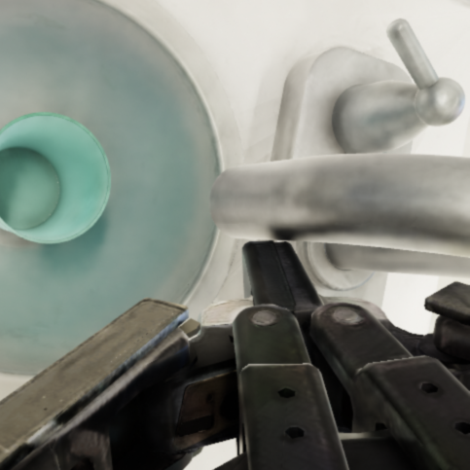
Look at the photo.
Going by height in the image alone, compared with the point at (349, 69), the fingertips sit lower.
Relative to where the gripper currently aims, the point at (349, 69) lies 53 mm right and 30 mm up.
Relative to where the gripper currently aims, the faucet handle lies 62 mm right and 22 mm up.
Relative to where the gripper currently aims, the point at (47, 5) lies 67 mm left and 55 mm up.
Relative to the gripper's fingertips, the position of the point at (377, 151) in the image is higher.
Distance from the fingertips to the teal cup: 167 mm.
